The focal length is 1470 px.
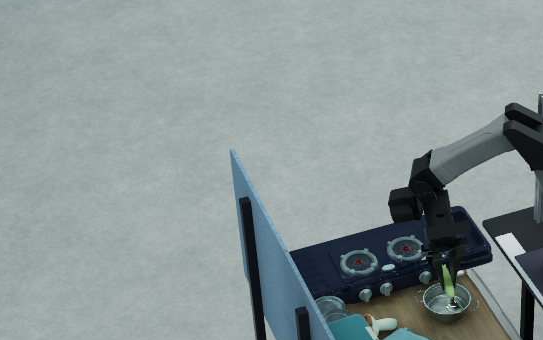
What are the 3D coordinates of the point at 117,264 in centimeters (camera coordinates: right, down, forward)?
(-45.4, 27.9, 433.7)

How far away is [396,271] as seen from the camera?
3.127m

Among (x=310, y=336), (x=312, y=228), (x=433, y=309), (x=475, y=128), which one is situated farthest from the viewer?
(x=475, y=128)

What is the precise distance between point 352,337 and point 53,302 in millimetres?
1615

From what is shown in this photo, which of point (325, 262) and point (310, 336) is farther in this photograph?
point (325, 262)

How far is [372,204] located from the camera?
4465mm

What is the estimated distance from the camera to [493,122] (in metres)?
2.887

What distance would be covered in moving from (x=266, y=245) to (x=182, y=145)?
1.773 m

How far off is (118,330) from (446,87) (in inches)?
58.84

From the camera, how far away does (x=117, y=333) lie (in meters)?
4.102

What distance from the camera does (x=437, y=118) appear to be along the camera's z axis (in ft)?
15.723

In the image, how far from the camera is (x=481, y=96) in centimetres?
487.2

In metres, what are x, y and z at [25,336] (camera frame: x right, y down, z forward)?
(-0.689, 0.467, 4.123)

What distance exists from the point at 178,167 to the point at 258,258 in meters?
1.551

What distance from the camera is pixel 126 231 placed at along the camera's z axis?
4.456 m

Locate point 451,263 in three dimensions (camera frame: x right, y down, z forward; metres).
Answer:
(0.373, 0.194, 3.032)

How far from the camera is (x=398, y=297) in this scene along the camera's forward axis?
3.126m

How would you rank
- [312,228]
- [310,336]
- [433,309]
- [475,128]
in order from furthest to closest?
[475,128] → [312,228] → [433,309] → [310,336]

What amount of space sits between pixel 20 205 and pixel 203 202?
0.577 meters

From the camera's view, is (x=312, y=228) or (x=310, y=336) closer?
(x=310, y=336)

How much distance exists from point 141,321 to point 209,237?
0.394 meters

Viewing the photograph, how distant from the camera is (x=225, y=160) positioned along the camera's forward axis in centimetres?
470.2

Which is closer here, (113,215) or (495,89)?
(113,215)
